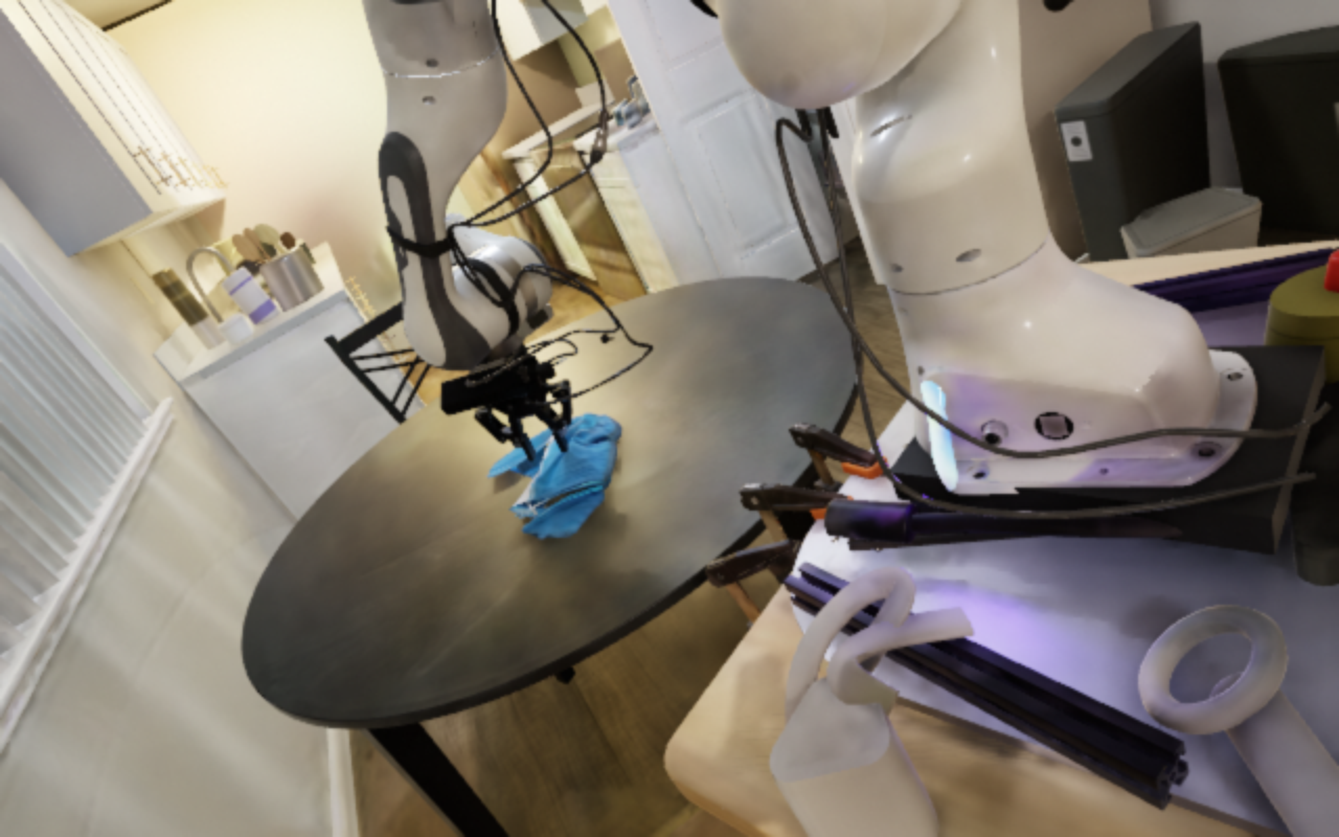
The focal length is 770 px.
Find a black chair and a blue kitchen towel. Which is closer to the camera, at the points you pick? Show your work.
Black chair: pixel (358, 337), depth ≈ 215.6 cm
Blue kitchen towel: pixel (584, 434), depth ≈ 111.9 cm
Comparison: 111.9 < 215.6
Closer: blue kitchen towel
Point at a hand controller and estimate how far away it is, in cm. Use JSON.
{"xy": [1298, 756], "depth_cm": 33.7}
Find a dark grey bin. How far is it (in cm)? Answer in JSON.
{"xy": [1155, 124], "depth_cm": 196.2}
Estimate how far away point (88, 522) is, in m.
1.53
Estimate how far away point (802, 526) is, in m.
0.99
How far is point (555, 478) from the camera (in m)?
1.06
